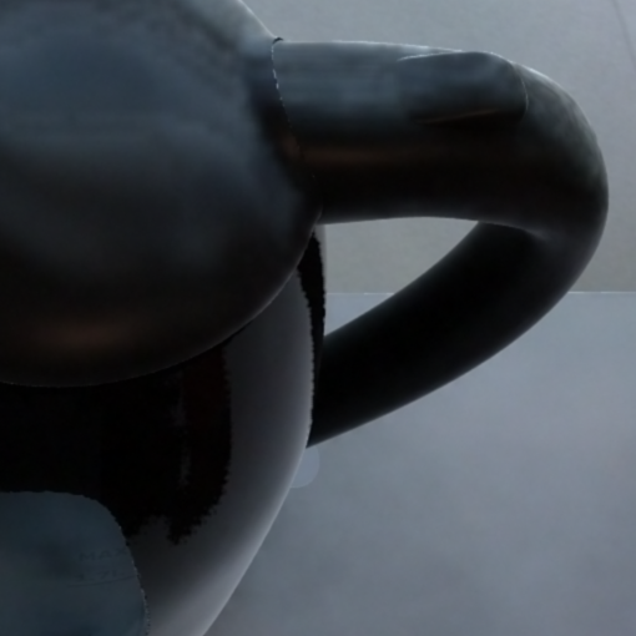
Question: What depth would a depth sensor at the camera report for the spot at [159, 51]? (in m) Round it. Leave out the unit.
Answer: 0.30

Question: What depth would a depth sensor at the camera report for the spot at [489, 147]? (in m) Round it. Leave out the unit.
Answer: 0.32

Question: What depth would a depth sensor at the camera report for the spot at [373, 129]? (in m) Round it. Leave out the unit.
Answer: 0.31

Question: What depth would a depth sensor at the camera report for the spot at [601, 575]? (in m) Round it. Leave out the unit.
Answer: 0.53

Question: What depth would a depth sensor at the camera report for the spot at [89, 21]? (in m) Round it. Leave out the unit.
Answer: 0.30

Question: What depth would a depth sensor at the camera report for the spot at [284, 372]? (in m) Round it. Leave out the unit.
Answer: 0.32

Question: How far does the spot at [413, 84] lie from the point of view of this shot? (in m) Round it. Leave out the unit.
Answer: 0.32

